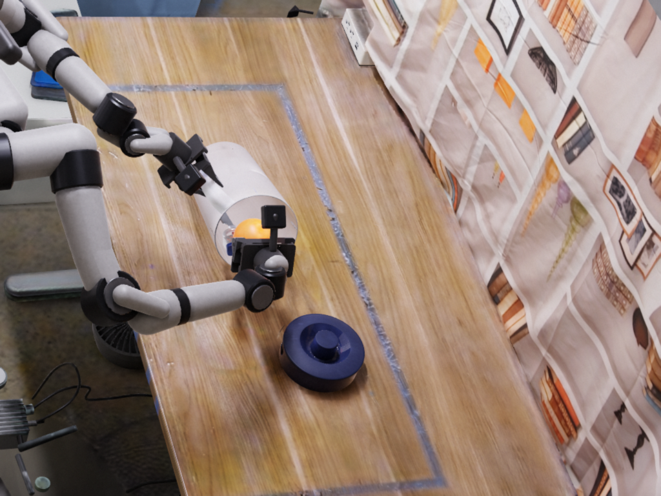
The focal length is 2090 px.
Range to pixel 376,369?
3.96 meters
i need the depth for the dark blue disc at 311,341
3.92 meters
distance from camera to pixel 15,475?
4.65 meters
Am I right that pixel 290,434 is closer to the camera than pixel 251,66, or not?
yep
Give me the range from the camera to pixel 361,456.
3.80 meters
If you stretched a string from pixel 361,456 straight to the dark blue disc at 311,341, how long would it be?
0.25 meters
